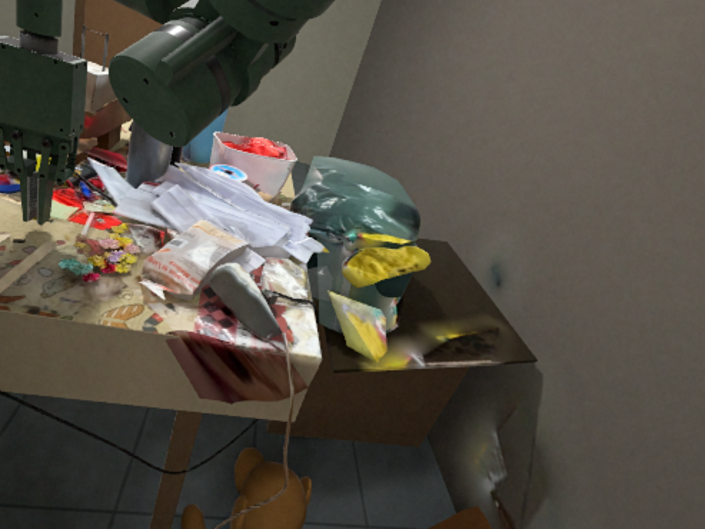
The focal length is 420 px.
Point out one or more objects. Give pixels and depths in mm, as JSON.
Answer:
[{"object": "yellow bag", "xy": [371, 260], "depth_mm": 830}, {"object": "clear bag", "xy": [316, 279], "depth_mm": 699}, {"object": "white folded sheets", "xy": [258, 236], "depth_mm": 685}]

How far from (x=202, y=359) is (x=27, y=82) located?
0.386 m

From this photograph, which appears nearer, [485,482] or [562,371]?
[562,371]

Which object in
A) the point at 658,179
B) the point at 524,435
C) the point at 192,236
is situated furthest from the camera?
the point at 524,435

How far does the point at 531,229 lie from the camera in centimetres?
130.0

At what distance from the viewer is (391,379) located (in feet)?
4.377

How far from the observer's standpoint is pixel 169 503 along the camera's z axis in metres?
0.878

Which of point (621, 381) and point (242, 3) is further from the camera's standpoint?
point (621, 381)

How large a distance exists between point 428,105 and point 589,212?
1.214 metres

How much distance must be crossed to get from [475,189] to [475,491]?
3.262 feet

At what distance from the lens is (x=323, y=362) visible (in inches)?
48.90

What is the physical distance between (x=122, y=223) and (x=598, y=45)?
1295 millimetres

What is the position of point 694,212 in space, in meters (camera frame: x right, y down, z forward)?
(0.680, -0.108, 0.891)

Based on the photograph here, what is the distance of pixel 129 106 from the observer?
27.9 centimetres

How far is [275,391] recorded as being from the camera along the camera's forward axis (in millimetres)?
564

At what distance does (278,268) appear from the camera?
26.97 inches

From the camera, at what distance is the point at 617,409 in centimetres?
97.5

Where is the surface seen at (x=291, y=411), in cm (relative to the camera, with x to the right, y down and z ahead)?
(-8.0, 18.4, 54.4)
